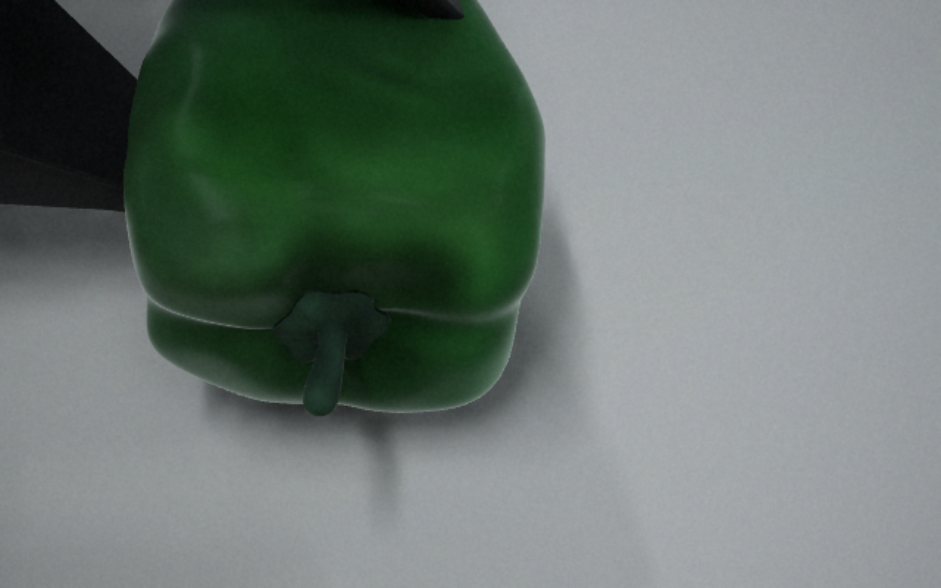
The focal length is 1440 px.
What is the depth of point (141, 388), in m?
0.274
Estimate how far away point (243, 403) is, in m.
0.273
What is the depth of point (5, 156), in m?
0.249
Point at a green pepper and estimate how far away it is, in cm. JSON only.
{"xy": [360, 216], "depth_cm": 21.6}
